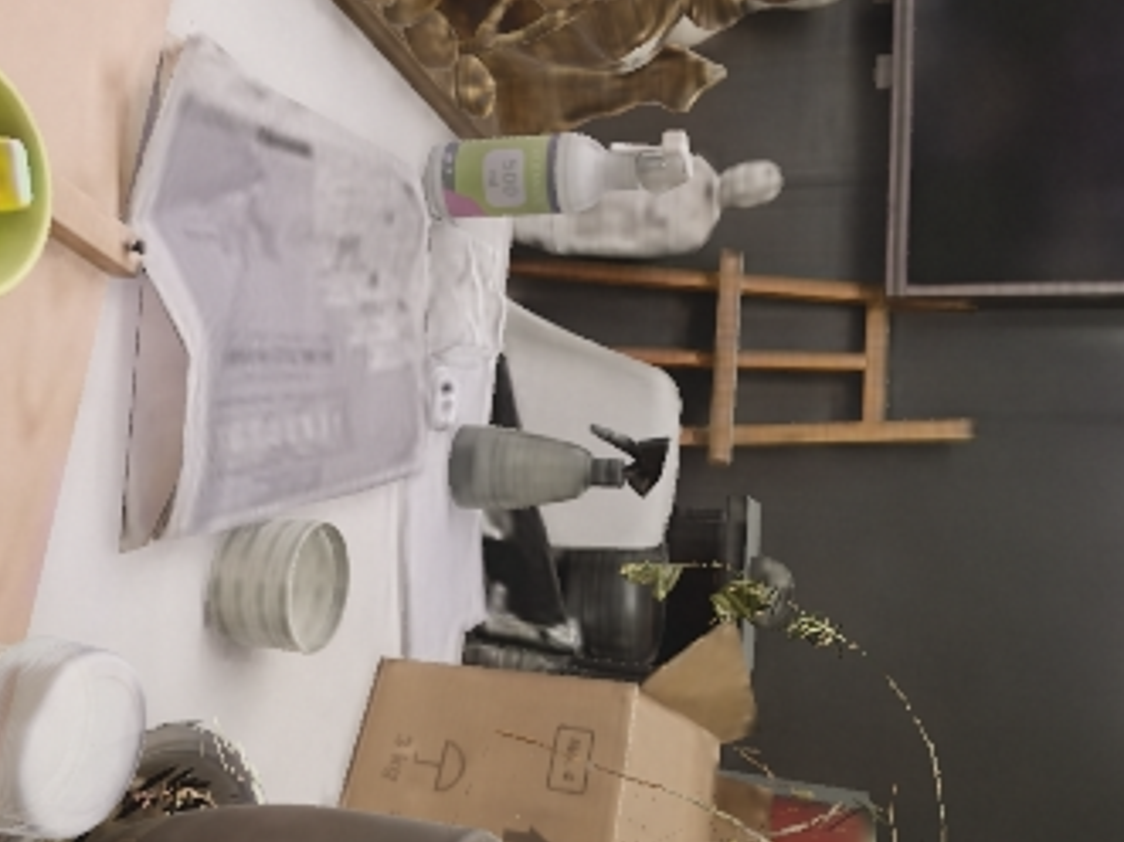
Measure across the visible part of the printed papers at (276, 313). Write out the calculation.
Physical size ≈ 26.8 cm
Edge pixels: (274, 516), (279, 92)
Size in the image = √((279 - 274)² + (516 - 92)²) = 424 px
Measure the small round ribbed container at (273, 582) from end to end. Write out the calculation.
Physical size ≈ 8.0 cm
Edge pixels: (272, 647), (285, 516)
Size in the image = √((285 - 272)² + (647 - 516)²) = 132 px
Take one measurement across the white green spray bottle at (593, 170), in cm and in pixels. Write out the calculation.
Physical size ≈ 23.1 cm
Edge pixels: (424, 183), (692, 164)
Size in the image = √((692 - 424)² + (183 - 164)²) = 269 px
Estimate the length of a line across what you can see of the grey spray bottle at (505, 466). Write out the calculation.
Physical size ≈ 13.6 cm
Edge pixels: (449, 466), (590, 466)
Size in the image = 590 - 449 = 141 px
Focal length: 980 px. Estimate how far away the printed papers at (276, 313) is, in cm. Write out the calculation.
Distance from the camera = focal length × physical size / size in the image = 980 × 26.8 / 424 = 61.9 cm
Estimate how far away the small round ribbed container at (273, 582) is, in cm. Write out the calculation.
Distance from the camera = focal length × physical size / size in the image = 980 × 8.0 / 132 = 59.4 cm
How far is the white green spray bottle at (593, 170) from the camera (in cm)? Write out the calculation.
Distance from the camera = focal length × physical size / size in the image = 980 × 23.1 / 269 = 84.2 cm
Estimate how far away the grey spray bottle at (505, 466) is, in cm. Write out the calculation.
Distance from the camera = focal length × physical size / size in the image = 980 × 13.6 / 141 = 94.5 cm
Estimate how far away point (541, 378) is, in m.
1.939
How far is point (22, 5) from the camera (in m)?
0.434
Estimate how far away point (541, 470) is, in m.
0.926
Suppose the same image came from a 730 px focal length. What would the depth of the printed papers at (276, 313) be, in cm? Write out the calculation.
Distance from the camera = focal length × physical size / size in the image = 730 × 26.8 / 424 = 46.1 cm
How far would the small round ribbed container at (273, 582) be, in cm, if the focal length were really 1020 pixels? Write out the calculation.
Distance from the camera = focal length × physical size / size in the image = 1020 × 8.0 / 132 = 61.8 cm
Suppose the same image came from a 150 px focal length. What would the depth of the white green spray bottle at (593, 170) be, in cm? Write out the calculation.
Distance from the camera = focal length × physical size / size in the image = 150 × 23.1 / 269 = 12.9 cm
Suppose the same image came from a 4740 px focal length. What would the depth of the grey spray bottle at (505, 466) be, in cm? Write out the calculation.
Distance from the camera = focal length × physical size / size in the image = 4740 × 13.6 / 141 = 457.2 cm
